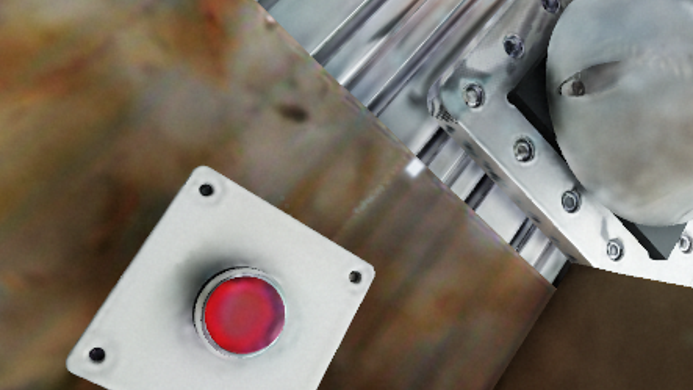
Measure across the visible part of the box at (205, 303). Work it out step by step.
True size ≈ 7.2 cm
Edge pixels: (129, 264), (326, 366)
Apparent size = √((326 − 129)² + (366 − 264)²) = 222 px
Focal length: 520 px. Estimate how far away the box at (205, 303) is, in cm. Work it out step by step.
Depth = focal length × true size / apparent size = 520 × 7.2 / 222 = 16.9 cm
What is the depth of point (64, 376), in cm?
22.1
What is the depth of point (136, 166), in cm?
24.0
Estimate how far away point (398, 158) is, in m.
0.29
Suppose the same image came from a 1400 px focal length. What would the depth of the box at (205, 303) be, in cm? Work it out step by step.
Depth = focal length × true size / apparent size = 1400 × 7.2 / 222 = 45.4 cm
